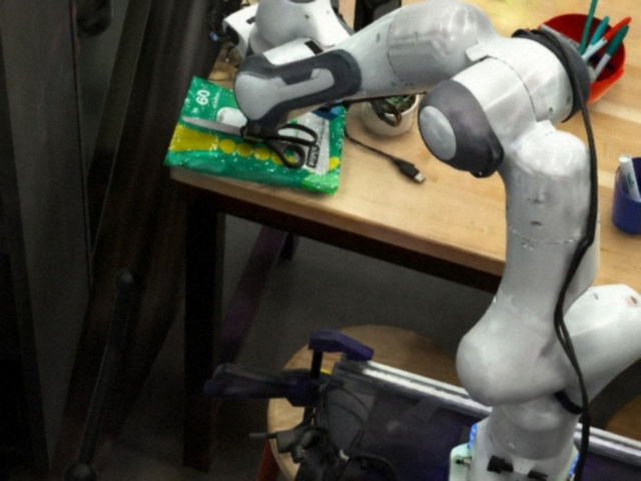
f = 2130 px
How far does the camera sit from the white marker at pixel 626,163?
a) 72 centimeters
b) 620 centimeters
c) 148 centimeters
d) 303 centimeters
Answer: d) 303 centimeters
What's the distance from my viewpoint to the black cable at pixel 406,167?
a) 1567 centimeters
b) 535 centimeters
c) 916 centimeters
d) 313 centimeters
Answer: d) 313 centimeters
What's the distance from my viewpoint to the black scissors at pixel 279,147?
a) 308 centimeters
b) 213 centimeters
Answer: a) 308 centimeters
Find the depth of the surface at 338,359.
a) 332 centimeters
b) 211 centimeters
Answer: a) 332 centimeters
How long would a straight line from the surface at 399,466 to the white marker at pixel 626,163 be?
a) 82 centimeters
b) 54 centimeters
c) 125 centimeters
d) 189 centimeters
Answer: b) 54 centimeters
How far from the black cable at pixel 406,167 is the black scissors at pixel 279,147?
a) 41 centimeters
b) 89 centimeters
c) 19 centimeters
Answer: c) 19 centimeters
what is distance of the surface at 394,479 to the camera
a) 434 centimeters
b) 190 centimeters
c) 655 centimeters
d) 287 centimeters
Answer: d) 287 centimeters
